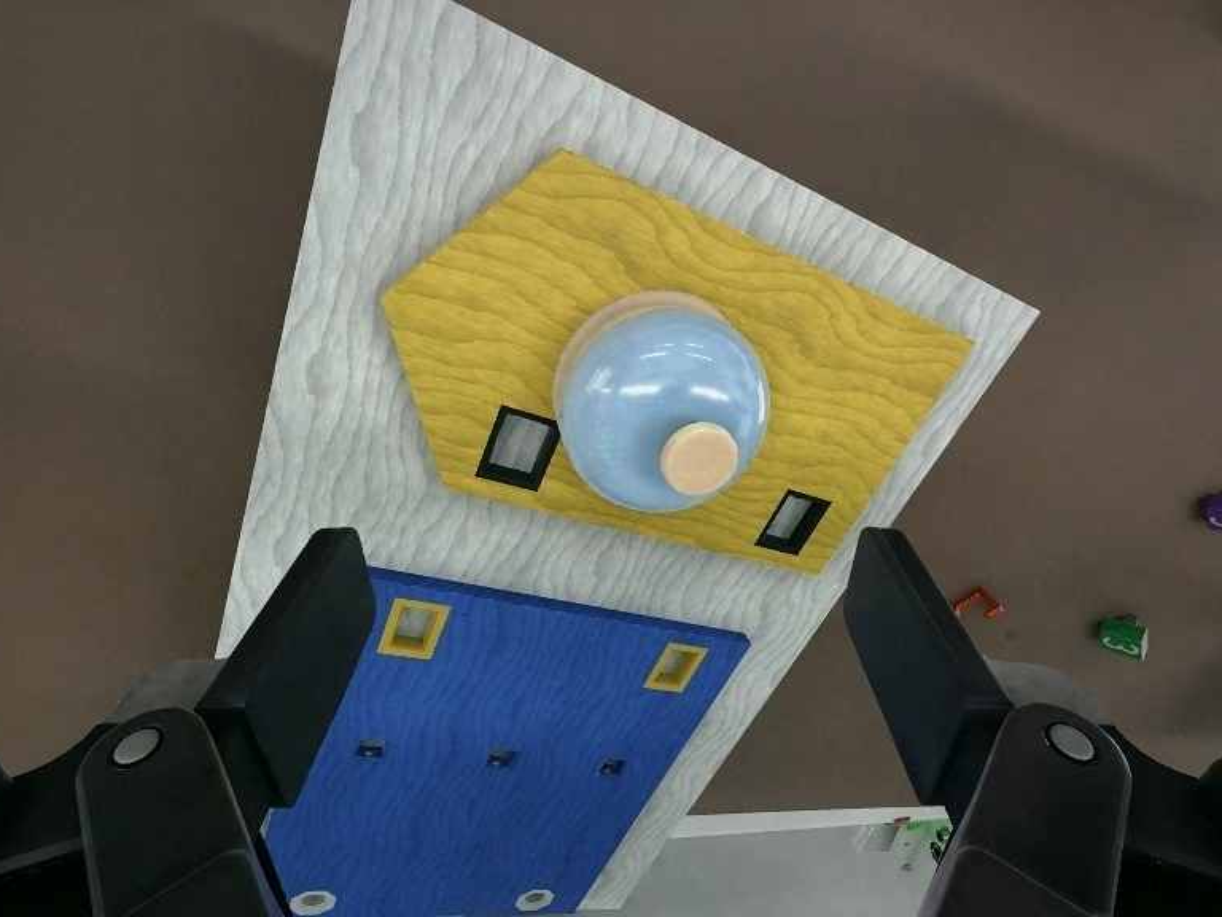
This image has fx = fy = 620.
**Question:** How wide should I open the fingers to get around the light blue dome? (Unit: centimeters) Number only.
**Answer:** 5.8

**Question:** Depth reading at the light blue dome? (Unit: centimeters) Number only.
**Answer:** 16.1

